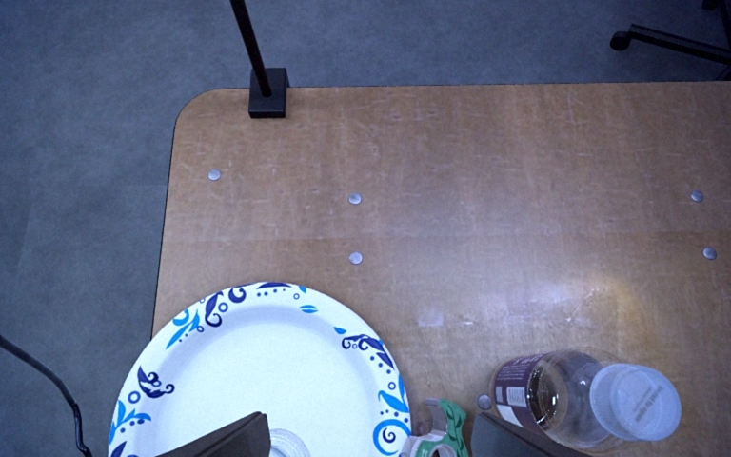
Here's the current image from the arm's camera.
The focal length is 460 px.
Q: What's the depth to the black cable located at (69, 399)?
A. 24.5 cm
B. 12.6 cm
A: A
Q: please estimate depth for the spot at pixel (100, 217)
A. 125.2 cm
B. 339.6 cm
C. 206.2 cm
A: A
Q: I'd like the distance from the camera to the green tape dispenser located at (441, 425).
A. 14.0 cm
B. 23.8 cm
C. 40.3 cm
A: C
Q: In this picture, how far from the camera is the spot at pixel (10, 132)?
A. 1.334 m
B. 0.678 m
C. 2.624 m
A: A
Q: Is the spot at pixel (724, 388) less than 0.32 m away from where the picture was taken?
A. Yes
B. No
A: B
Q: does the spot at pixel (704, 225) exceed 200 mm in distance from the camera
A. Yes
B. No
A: A
